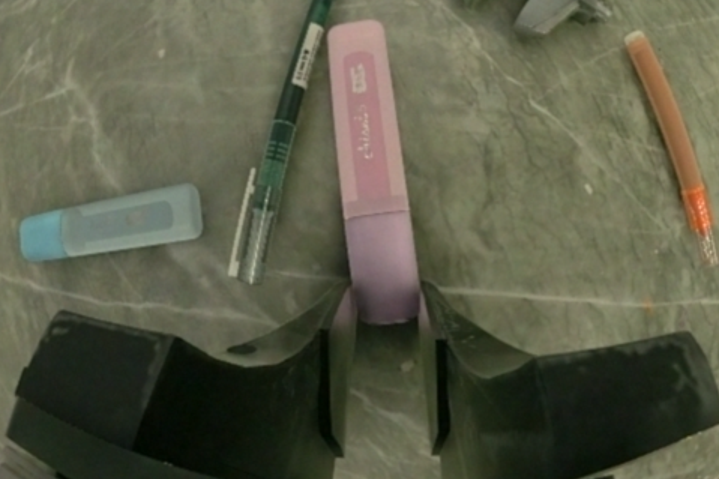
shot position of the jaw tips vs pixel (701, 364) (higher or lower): Higher.
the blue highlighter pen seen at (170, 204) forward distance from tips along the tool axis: 1.9 cm.
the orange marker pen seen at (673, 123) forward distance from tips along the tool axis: 4.9 cm.
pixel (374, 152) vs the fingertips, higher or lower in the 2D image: Higher.
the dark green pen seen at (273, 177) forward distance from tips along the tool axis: 3.0 cm.
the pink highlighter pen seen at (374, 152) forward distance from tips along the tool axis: 3.0 cm.
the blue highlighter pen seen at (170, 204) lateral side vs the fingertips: Left.
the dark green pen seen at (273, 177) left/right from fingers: 4.5 cm left.
